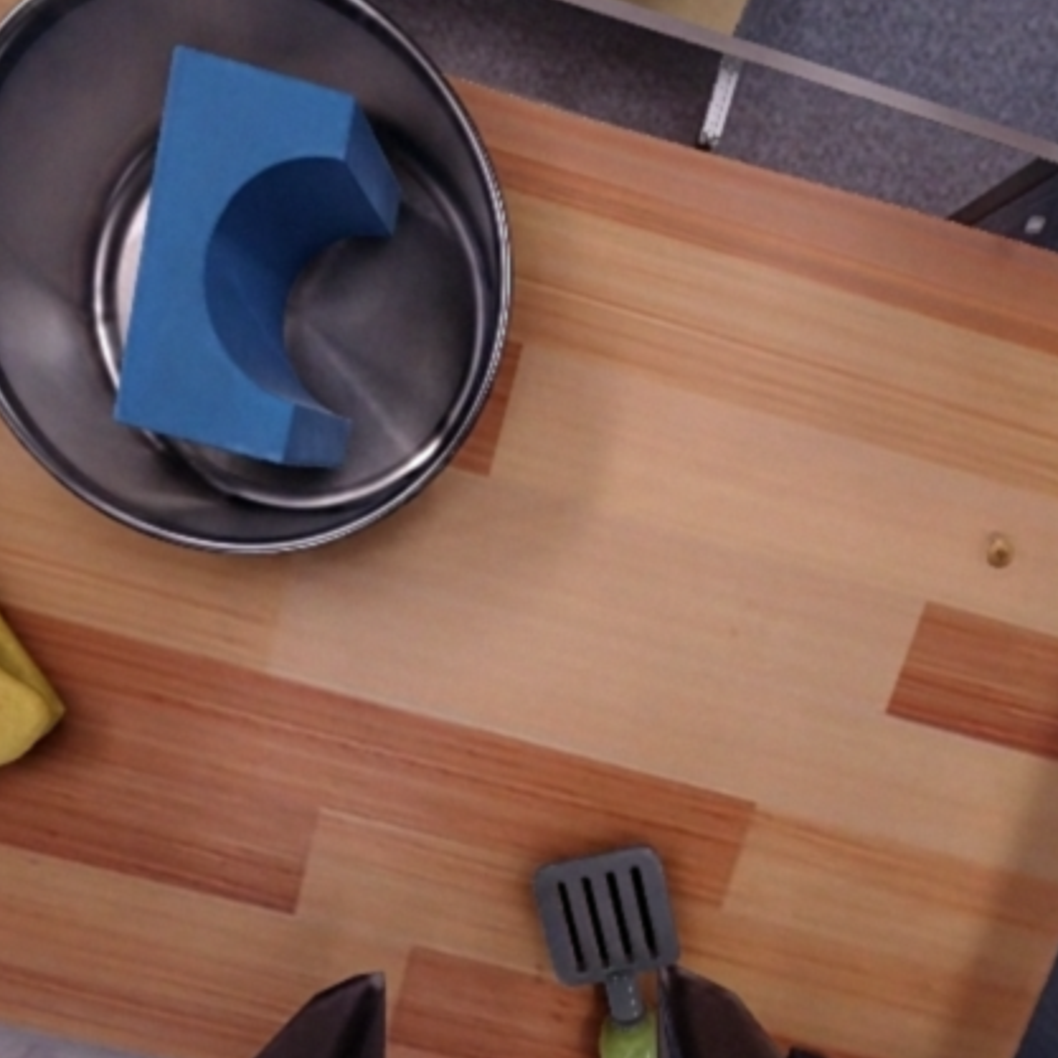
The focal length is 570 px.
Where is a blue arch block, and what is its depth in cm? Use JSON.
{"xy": [234, 260], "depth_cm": 10.3}
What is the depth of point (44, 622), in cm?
13.6
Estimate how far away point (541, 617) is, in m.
0.137
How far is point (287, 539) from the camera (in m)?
0.106
